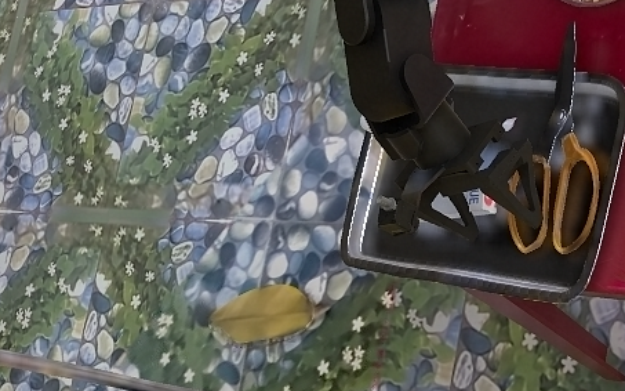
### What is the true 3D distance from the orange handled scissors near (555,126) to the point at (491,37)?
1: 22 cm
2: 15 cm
2

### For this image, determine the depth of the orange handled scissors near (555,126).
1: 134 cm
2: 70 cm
1

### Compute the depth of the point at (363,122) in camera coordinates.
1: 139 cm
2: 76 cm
1

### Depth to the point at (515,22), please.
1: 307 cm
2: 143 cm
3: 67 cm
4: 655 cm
2

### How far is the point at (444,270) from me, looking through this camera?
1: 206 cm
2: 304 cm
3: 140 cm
3

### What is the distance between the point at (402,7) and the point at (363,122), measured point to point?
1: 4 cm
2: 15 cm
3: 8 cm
2

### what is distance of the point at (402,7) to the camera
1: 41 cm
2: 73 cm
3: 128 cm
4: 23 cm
3

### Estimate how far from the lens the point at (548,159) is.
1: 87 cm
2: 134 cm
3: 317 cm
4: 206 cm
2

